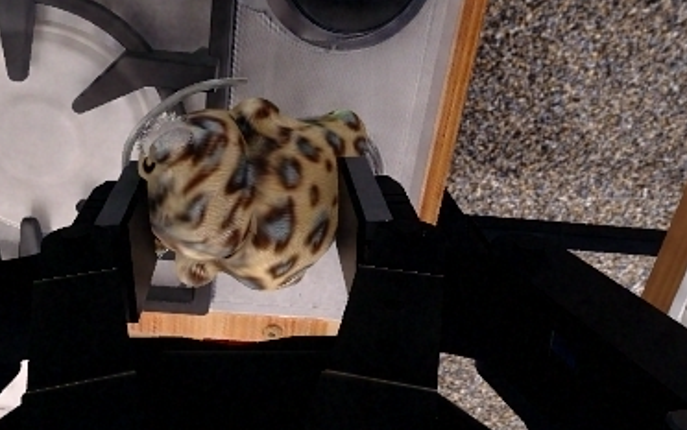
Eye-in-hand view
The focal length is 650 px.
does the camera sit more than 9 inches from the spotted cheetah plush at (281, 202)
No.
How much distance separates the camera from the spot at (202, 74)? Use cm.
20.0
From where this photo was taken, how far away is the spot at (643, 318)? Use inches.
3.9
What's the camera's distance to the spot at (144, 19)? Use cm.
20.7
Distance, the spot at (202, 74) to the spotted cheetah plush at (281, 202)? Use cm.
7.7
